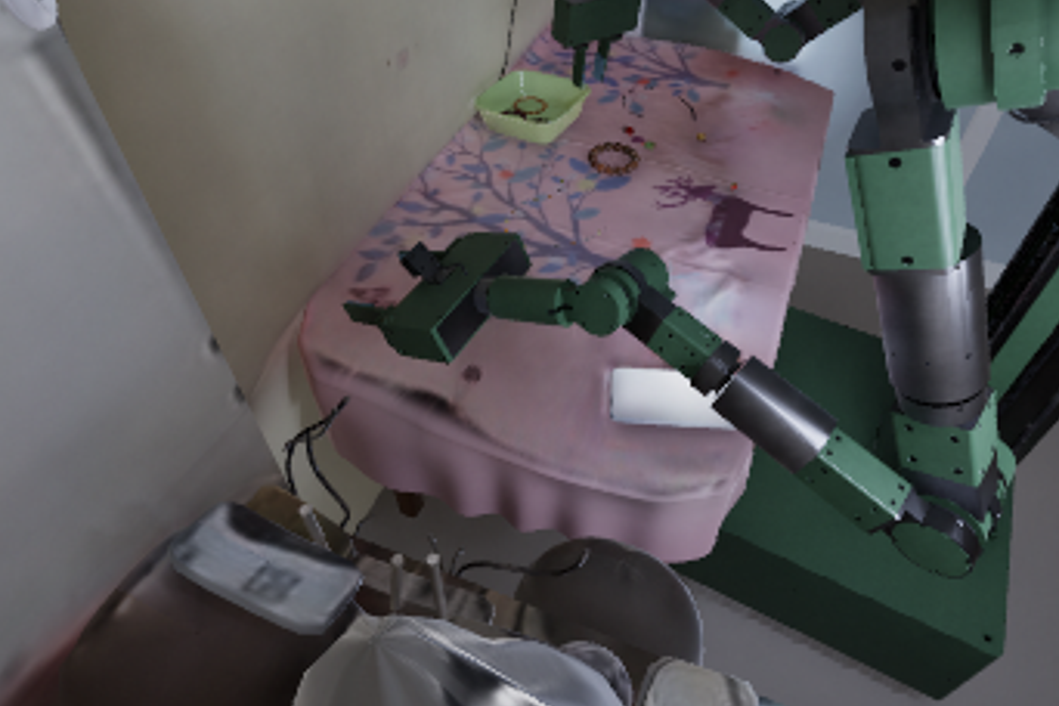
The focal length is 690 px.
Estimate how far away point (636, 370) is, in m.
0.86
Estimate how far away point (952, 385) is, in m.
0.47
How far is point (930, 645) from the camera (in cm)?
94.2
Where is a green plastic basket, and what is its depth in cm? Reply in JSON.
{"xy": [509, 94], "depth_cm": 133.0}
